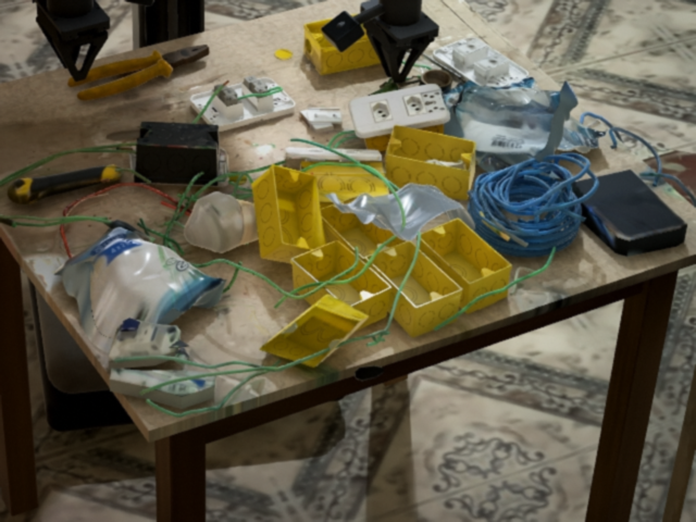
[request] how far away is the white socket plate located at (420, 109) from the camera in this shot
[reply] approximately 255 centimeters
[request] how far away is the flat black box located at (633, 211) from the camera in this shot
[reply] approximately 243 centimeters
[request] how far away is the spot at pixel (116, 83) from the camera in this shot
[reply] approximately 261 centimeters
